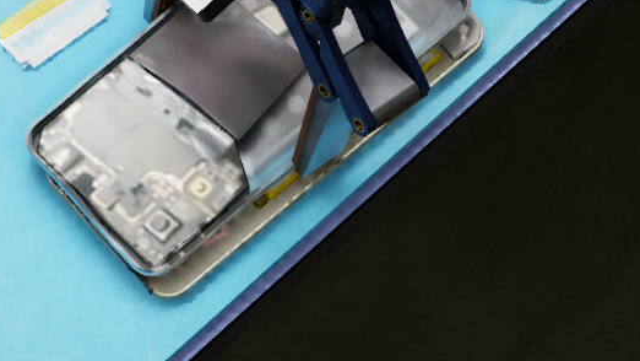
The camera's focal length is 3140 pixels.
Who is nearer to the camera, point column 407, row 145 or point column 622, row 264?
point column 407, row 145
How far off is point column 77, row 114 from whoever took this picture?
3.9 ft
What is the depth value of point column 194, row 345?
3.8 ft
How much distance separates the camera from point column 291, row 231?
3.9 ft
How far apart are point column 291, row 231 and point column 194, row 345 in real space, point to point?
0.2 ft
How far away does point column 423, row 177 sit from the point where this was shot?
6.6 ft
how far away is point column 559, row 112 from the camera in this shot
6.6 ft
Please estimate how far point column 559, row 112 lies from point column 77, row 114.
2.9 ft
